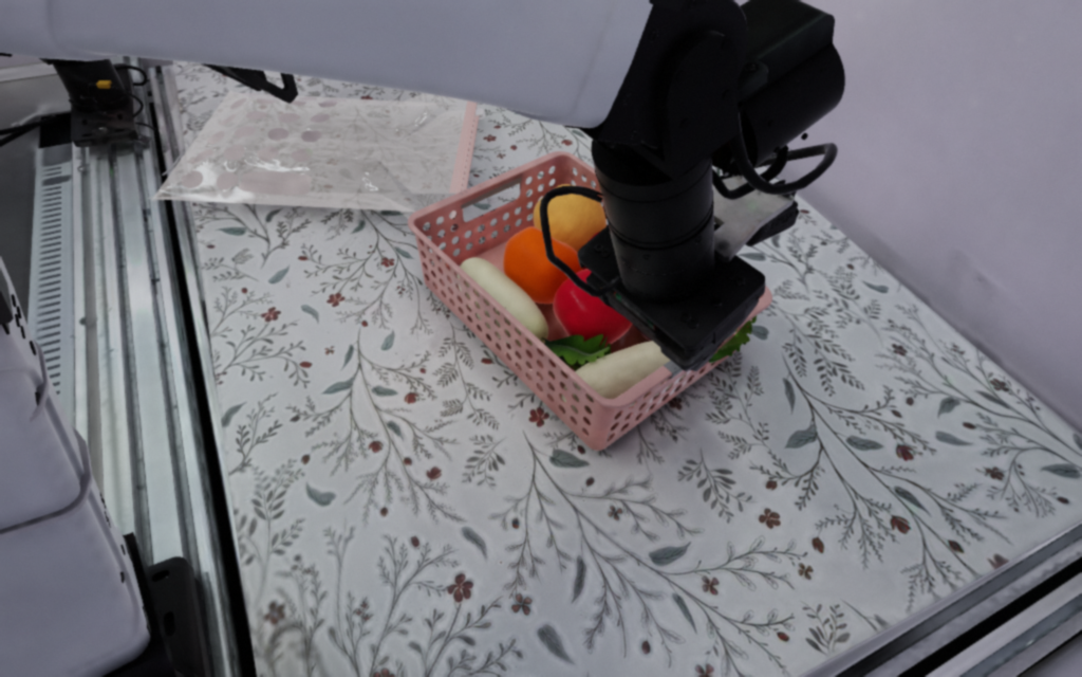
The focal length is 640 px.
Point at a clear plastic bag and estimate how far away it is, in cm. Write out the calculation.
Pixel: (406, 135)
Opposite edges: (193, 141), (472, 159)
Size in pixels = √((472 - 193)² + (159 - 141)²) = 280 px
Actual size ≈ 34.9 cm
Distance = focal length × actual size / size in pixels = 640 × 34.9 / 280 = 79.8 cm
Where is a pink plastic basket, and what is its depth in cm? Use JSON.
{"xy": [545, 363], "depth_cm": 53.2}
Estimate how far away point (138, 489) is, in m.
0.517
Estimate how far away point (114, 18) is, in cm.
13.5
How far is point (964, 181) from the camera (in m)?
0.650
